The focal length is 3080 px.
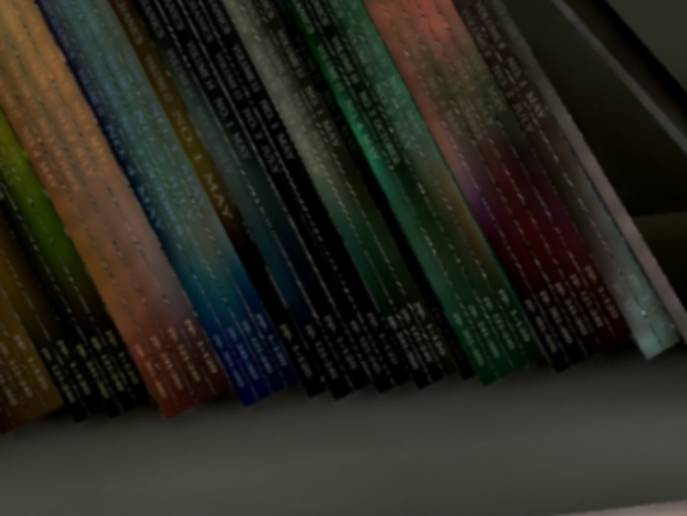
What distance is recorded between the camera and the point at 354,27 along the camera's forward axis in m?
1.185

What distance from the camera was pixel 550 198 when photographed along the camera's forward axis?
1228 mm

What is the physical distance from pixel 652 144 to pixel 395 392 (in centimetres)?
23.3

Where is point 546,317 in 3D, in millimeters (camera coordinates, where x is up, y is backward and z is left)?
(-24, -1246, -82)

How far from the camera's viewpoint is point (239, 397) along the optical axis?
1235 millimetres

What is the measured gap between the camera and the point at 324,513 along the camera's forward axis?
114.3 centimetres

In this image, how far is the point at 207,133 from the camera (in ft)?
3.912

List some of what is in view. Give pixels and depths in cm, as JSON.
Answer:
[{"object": "green journal", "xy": [442, 252], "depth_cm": 122.3}]

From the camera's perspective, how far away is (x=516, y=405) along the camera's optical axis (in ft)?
4.030

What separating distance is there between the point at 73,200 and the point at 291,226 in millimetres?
87

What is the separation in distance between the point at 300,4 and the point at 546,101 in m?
0.112

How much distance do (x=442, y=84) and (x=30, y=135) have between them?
16.1 cm

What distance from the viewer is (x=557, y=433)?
120.1cm

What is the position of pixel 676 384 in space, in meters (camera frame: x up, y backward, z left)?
(-0.051, -1.239, -0.134)

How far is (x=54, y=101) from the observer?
1.177 metres
